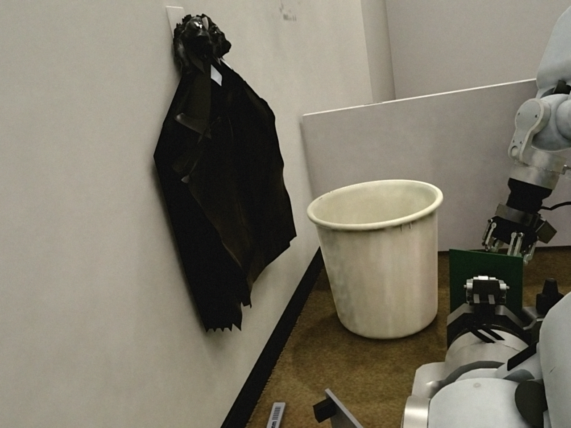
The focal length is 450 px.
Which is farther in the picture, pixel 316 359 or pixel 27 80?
pixel 316 359

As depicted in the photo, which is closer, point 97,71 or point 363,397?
point 97,71

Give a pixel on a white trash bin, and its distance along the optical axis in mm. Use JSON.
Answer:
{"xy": [369, 217], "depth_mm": 1014}

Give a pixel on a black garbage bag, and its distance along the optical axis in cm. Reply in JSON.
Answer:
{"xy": [237, 180], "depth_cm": 65.5}

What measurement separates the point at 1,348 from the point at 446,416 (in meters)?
0.341

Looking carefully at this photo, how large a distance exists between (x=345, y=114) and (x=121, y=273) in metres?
0.754

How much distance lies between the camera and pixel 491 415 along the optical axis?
10.24 inches

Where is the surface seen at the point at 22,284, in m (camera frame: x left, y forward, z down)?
(0.225, 0.383, 0.060)

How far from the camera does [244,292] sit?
590 mm

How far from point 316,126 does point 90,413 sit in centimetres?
85.0

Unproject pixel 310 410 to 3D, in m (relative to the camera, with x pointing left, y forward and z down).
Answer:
(-0.042, 0.738, 0.325)

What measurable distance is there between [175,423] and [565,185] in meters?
0.957

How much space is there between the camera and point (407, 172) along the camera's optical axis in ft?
3.632

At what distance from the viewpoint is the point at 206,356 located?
65.2 cm

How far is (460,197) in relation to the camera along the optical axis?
109.2 cm

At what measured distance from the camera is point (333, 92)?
1.529 m

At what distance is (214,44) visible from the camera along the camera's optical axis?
616 millimetres

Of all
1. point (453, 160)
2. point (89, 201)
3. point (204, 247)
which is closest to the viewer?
point (89, 201)

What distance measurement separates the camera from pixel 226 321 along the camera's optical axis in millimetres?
628
